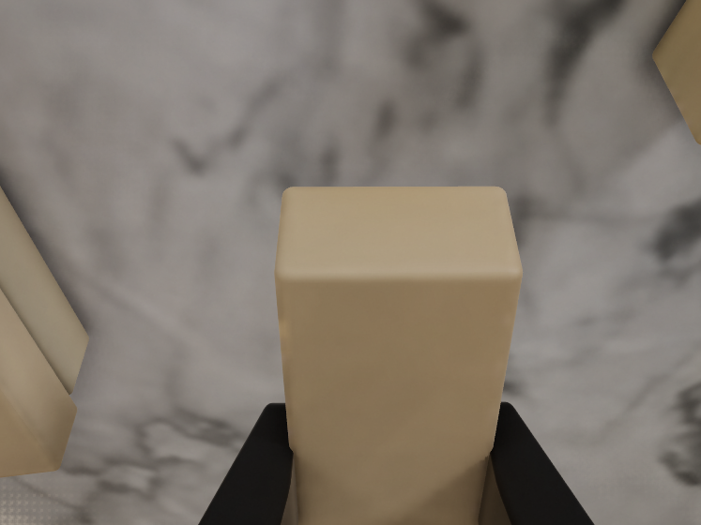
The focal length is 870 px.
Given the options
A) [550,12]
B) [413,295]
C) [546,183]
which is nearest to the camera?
[413,295]

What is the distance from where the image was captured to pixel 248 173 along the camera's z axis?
14.7 centimetres

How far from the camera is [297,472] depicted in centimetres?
10.8

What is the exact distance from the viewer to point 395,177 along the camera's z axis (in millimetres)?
147

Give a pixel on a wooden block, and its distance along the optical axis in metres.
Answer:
(411, 285), 0.087 metres

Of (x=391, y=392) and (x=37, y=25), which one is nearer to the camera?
(x=391, y=392)

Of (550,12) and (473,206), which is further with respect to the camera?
(550,12)

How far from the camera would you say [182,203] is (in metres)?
0.15

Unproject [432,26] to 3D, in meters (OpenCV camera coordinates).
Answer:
(0.012, -0.035, 0.129)

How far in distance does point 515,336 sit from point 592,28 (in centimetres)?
6.6

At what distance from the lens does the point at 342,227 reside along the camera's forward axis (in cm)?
9.1

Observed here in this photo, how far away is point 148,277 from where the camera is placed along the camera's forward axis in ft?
0.54

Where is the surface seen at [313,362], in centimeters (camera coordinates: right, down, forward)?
(-0.4, 1.1, 9.5)

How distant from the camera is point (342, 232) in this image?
0.297 feet

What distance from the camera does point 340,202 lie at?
0.09m

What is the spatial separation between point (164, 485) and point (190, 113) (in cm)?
10.5

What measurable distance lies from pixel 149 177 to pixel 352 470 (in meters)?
0.07

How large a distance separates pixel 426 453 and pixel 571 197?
0.208ft
